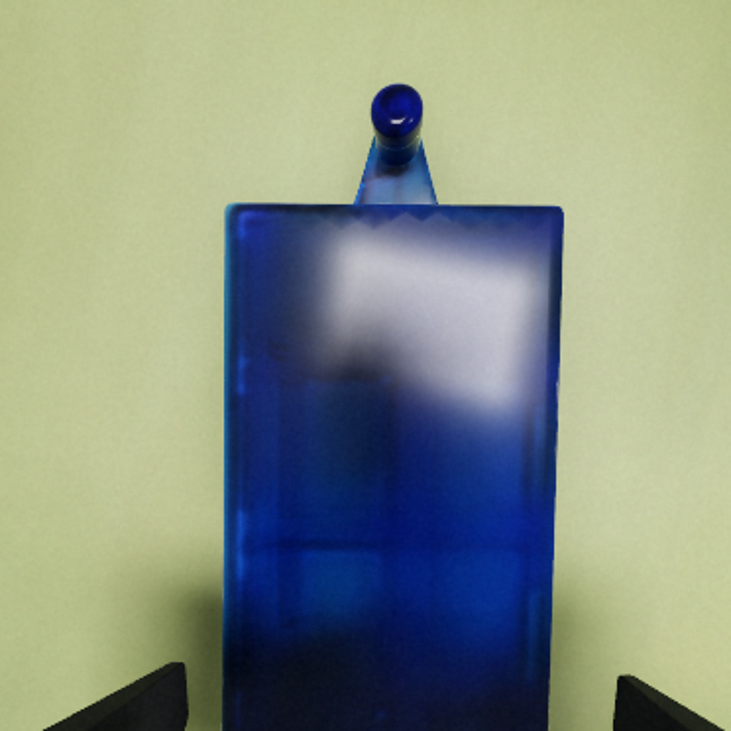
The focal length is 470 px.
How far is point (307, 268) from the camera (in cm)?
10.3
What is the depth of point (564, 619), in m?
0.149
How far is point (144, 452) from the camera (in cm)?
14.8
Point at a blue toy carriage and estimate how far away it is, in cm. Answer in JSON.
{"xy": [431, 651], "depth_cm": 10.5}
